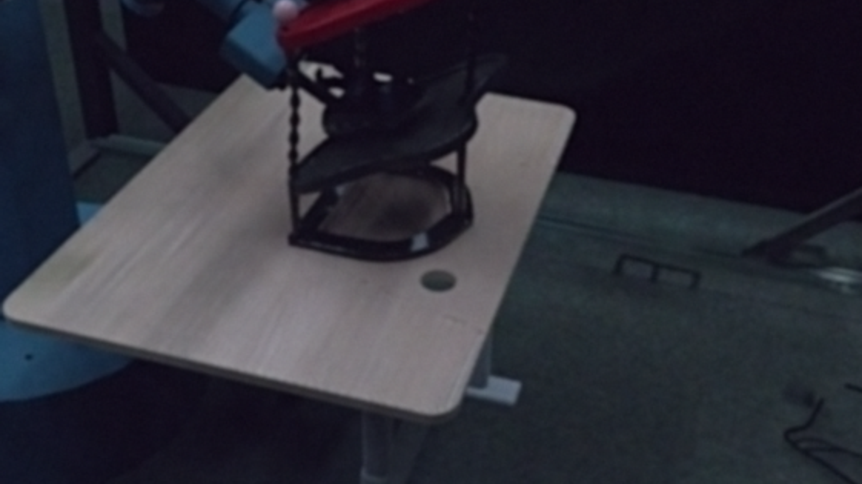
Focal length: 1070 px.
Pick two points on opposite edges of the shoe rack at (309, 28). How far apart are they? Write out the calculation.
True span ~ 28.9 cm
Edges: (285, 65), (494, 86)
Span in pixels = sqrt((494 - 285)**2 + (86 - 65)**2) = 210 px
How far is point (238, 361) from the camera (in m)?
1.276
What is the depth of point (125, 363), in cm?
173.2
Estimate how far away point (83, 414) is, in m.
1.715
